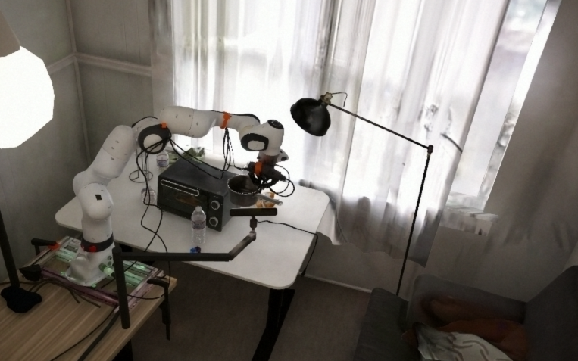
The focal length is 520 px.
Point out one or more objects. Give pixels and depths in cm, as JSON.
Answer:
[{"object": "clear water bottle", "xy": [197, 222], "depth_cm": 233.3}, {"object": "silver saucepan", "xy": [240, 185], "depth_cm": 237.6}, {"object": "black lamp", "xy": [311, 122], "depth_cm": 232.9}]

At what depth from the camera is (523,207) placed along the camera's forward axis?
2.746m

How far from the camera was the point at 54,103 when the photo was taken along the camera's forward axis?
2.955m

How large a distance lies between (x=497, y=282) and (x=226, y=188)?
1703 millimetres

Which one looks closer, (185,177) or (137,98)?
(185,177)

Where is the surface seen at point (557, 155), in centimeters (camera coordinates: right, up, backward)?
(131.4, 12.2, -255.8)

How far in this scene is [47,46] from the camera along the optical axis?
2.788 metres

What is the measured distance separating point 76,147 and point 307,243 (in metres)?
1.679

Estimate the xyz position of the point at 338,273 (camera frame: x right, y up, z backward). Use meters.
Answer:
(0.312, -0.591, -3.308)

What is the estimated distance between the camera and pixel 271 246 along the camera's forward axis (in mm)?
2453

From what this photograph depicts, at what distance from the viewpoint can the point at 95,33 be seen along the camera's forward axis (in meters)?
2.920

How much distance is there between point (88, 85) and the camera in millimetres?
3113

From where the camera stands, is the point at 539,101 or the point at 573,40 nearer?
the point at 573,40

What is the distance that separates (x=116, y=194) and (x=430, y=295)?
162.7cm

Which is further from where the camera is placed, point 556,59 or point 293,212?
point 293,212

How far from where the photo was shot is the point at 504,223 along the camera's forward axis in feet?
9.266

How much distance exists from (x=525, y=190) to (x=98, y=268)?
2096 millimetres

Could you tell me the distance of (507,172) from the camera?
2.668 metres
